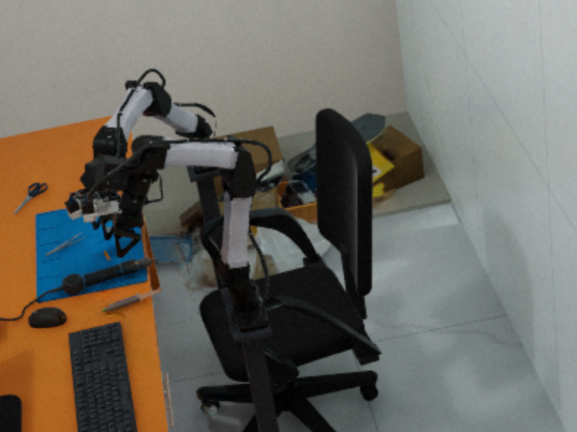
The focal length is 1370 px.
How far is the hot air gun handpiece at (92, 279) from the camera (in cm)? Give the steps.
Physical span ≈ 26.3 cm
Edges: (52, 289), (149, 265)
Span in the image = √((149 - 52)² + (289 - 265)²) = 100 px
Depth = focal length × physical span / span in the image = 1370 × 26.3 / 100 = 360.3 cm
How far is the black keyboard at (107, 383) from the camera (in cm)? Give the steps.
Physical span ≈ 13.8 cm
Edges: (73, 389), (130, 380)
Span in the image = √((130 - 73)² + (389 - 380)²) = 58 px
Depth = focal length × physical span / span in the image = 1370 × 13.8 / 58 = 326.0 cm
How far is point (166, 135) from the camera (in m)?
5.492
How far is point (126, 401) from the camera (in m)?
3.186
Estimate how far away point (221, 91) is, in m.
5.421
